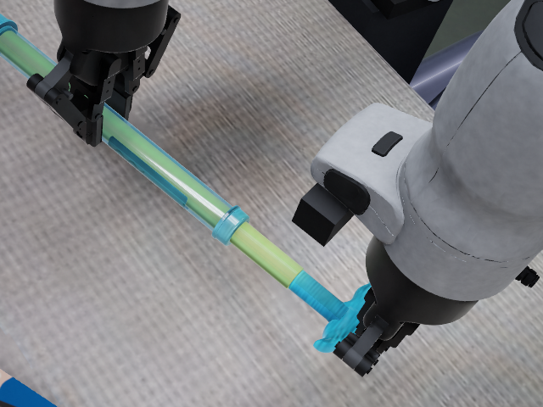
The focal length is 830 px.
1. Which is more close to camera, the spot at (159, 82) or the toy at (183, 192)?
the toy at (183, 192)
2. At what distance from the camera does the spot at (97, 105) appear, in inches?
24.1 inches
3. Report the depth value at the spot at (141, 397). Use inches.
24.9 inches
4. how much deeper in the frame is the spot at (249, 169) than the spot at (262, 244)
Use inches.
5.8 inches
